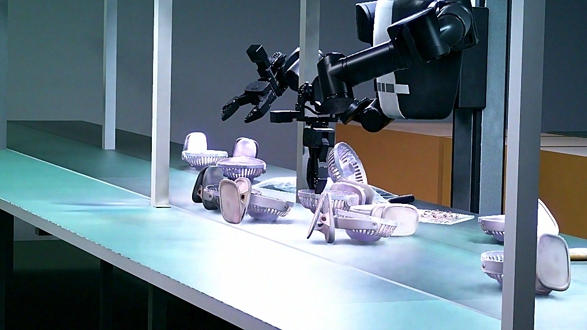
The clear plastic bag located at (282, 182) has a depth from the camera of 533 cm.
In the real scene, the clear plastic bag located at (282, 182) and the white fan housing located at (366, 233) are separated by 129 cm, point to point.
The distance from the camera to point (319, 235) comes out to 423 cm.
Between the white fan housing located at (366, 233) and point (511, 274), the more distant from the lens is the white fan housing located at (366, 233).
A string stretched from point (319, 235) to point (156, 289) would measure 74 cm.
Looking through the camera, point (540, 266) is about 334 cm away.
